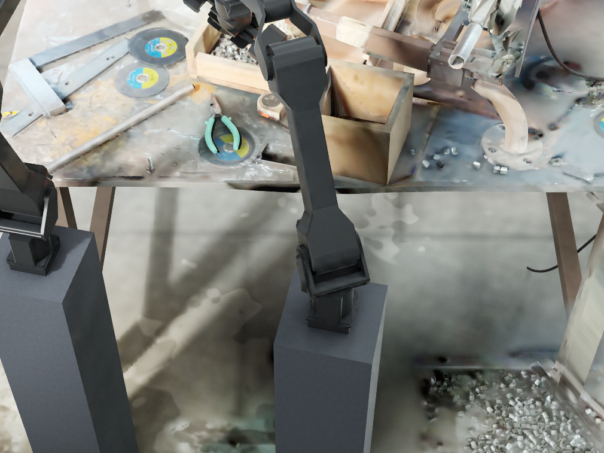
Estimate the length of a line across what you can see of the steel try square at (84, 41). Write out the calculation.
Real size ≈ 26.0 cm
Endpoints: (33, 61), (158, 13)
Size in the image = √((158 - 33)² + (61 - 13)²) = 134 px
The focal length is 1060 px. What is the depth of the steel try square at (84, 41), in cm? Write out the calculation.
Depth = focal length · real size / size in the image = 1060 · 26.0 / 134 = 205.7 cm
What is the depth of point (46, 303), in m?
1.576
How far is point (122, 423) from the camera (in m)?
1.993
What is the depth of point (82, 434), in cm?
185.0
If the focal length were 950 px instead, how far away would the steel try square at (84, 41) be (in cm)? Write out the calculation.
Depth = focal length · real size / size in the image = 950 · 26.0 / 134 = 184.3 cm
